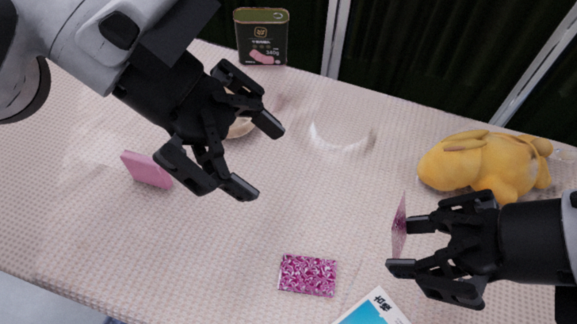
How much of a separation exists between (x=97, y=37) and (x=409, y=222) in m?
0.361

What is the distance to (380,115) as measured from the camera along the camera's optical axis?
2.379 ft

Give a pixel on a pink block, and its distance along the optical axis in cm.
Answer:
(137, 164), 55.9 cm

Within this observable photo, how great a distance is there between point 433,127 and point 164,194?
549 mm

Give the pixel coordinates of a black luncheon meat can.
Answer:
(272,33)

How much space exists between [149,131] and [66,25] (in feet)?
1.419

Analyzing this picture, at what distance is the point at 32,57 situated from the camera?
11.66 inches

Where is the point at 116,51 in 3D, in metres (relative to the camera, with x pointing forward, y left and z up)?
(0.266, 0.128, 0.082)

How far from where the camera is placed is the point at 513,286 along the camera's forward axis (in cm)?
51.4

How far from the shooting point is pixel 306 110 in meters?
0.726

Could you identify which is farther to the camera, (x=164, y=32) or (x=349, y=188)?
(x=349, y=188)

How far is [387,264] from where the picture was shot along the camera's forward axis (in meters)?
0.373

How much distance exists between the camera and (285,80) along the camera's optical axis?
780 mm

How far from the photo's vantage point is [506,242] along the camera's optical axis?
0.283 meters

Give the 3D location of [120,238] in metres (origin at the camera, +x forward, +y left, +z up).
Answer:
(0.547, 0.266, -0.123)

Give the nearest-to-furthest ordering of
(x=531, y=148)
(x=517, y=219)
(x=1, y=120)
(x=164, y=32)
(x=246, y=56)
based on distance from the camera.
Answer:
(x=164, y=32) < (x=517, y=219) < (x=1, y=120) < (x=531, y=148) < (x=246, y=56)

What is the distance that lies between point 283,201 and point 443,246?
0.281 m

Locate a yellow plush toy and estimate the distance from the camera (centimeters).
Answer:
(462, 153), 54.9 centimeters

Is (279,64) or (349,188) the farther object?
(279,64)

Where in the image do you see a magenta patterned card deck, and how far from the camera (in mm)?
[293,272], 515 mm

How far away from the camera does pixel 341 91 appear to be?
0.765 metres
